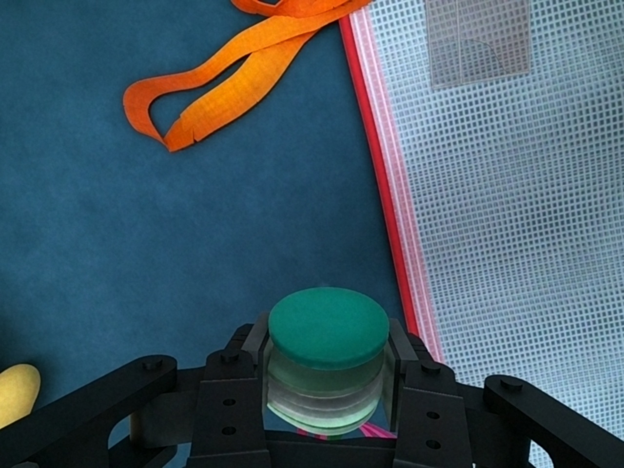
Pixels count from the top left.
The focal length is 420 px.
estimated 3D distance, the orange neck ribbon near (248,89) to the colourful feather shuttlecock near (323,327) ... 136 mm
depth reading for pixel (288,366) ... 128 mm
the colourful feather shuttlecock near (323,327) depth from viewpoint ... 125 mm
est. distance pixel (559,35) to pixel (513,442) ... 185 mm
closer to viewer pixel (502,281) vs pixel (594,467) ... pixel (594,467)
